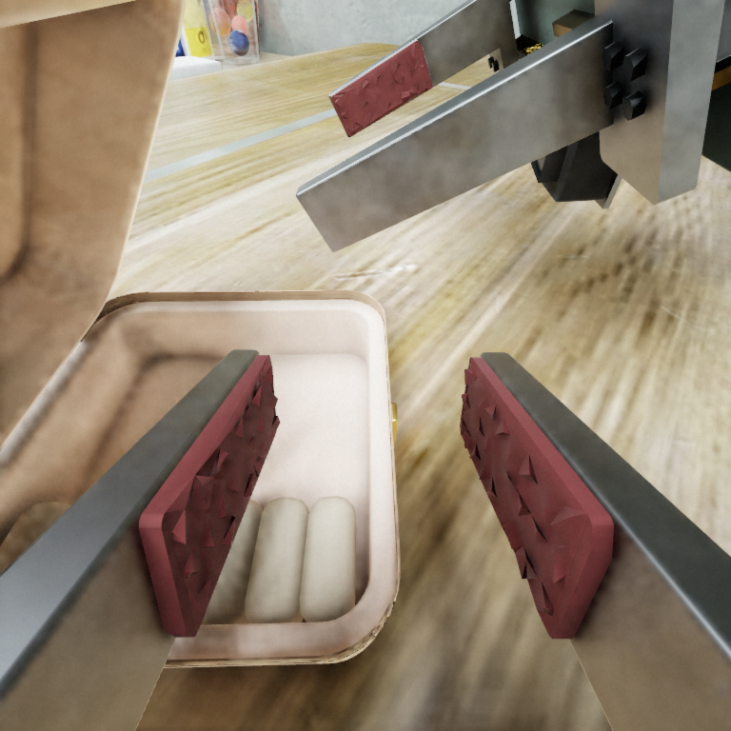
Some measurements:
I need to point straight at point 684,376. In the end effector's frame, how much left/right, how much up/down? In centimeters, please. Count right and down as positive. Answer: +11.8, +2.4
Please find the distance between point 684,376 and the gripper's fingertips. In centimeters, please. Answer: 13.4
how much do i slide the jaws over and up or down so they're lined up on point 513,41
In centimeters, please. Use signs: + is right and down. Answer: +5.7, -9.3
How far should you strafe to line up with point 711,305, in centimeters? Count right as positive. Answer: +15.5
